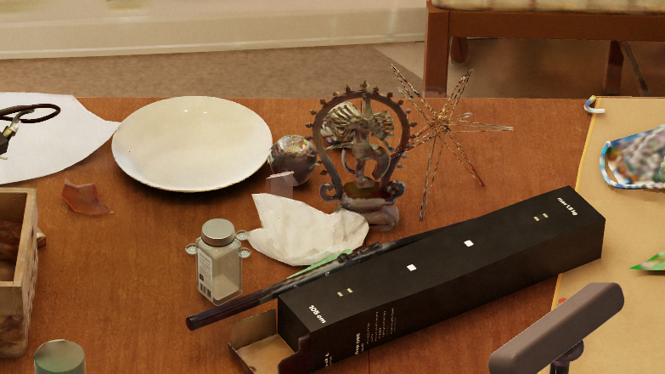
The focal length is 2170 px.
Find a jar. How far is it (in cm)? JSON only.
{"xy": [212, 280], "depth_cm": 273.0}
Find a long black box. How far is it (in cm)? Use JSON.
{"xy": [514, 257], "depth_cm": 272.7}
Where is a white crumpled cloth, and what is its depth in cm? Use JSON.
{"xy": [290, 240], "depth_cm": 281.3}
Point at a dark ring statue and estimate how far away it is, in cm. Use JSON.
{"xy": [383, 201], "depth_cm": 283.8}
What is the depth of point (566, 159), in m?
2.979
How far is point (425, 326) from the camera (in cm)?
271.8
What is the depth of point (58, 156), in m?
2.989
